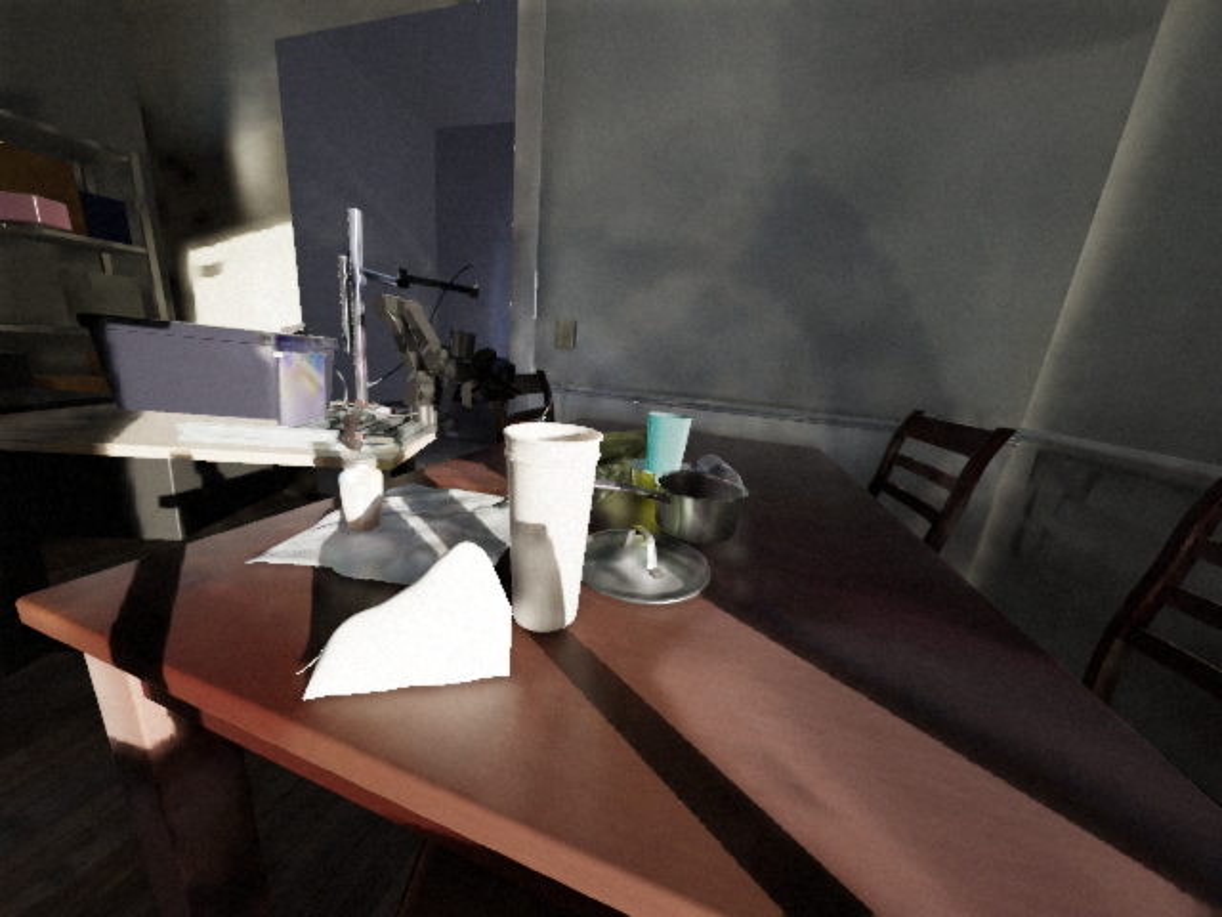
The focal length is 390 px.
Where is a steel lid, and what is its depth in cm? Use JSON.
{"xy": [638, 577], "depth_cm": 49.0}
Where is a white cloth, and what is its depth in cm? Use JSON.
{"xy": [461, 646], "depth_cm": 32.3}
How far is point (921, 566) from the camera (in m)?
0.61
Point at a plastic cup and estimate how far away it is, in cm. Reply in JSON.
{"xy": [673, 434], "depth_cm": 75.8}
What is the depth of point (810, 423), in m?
1.52
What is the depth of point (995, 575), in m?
1.33
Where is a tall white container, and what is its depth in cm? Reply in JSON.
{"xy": [550, 520], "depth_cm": 35.4}
